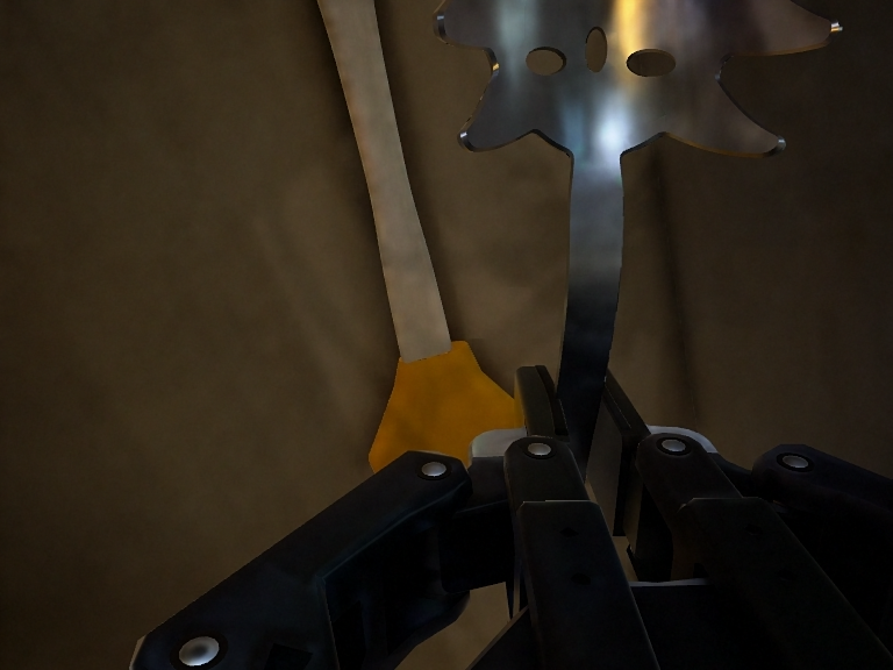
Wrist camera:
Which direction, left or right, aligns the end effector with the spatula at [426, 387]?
Left.
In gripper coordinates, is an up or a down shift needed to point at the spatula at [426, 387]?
The gripper should go down.
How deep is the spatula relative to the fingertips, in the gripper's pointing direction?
It's 9.2 centimeters.
